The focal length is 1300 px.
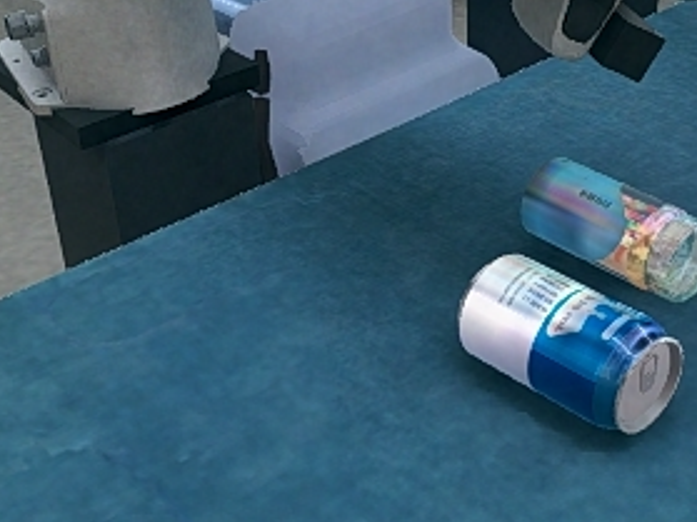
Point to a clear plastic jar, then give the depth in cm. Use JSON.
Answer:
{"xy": [585, 203], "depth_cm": 81.0}

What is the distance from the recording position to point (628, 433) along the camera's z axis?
0.69 m

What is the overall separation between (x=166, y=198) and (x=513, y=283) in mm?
439

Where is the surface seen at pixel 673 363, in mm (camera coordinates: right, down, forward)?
(174, 55, 698)

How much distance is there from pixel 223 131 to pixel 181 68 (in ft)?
0.23

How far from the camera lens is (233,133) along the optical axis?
1.09 m

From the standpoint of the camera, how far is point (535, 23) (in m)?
0.67

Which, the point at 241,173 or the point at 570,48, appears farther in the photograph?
the point at 241,173

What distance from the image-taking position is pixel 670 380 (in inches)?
27.64

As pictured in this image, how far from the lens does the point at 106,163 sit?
3.368ft

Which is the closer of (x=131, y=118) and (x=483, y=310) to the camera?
(x=483, y=310)

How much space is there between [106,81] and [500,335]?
0.46 meters

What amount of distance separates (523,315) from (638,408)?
7.7 centimetres

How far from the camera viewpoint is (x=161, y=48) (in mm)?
1024

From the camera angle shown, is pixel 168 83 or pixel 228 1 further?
pixel 228 1

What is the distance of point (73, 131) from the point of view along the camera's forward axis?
101.5 centimetres

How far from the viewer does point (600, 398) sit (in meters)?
0.67

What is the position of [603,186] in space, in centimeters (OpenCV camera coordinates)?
(15.9, -4.7, 81.4)
